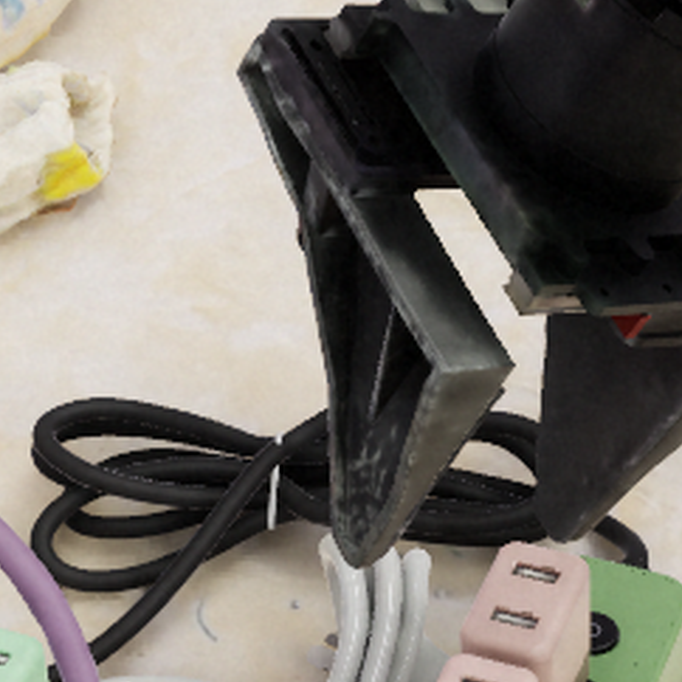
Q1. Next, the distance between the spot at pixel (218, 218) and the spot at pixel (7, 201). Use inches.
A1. 2.9 inches

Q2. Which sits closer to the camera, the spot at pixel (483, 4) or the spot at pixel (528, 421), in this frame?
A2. the spot at pixel (483, 4)

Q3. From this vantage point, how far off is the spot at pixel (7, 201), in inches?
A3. 44.6 inches

